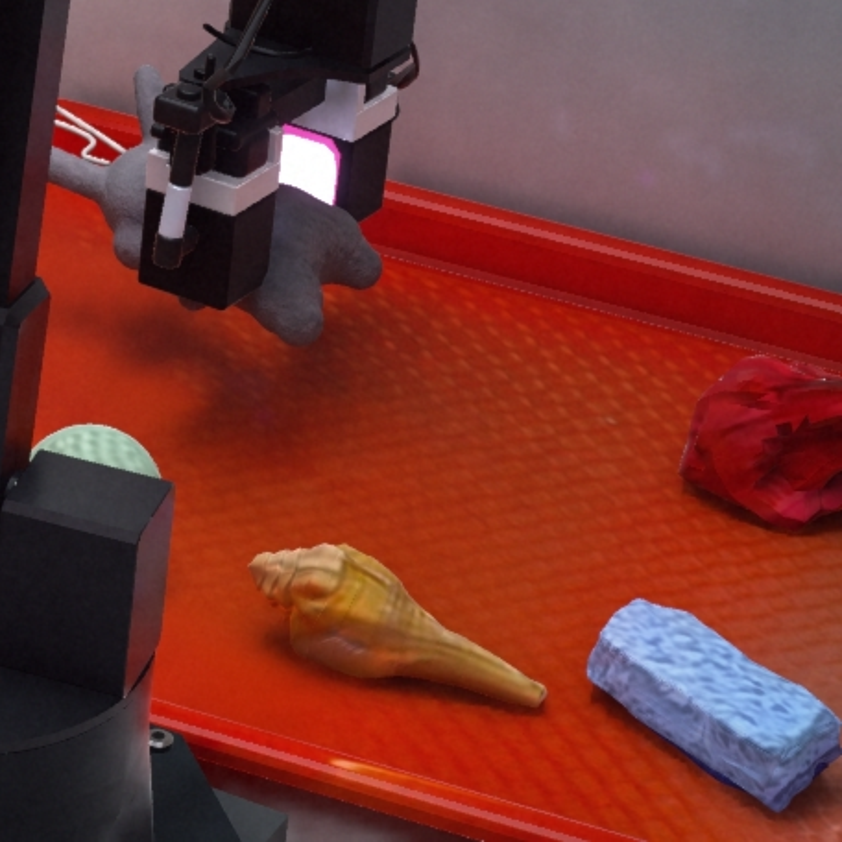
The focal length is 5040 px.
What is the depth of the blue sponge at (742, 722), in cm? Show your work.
Physical span ≈ 7.0 cm
Edges: (602, 630), (820, 773)
Span in the image = sqrt((820 - 602)^2 + (773 - 630)^2) = 261 px
Depth = focal length * physical span / span in the image = 5040 * 7.0 / 261 = 135.2 cm
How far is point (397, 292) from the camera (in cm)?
153.7
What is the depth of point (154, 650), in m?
1.204
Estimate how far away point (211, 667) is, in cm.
135.1
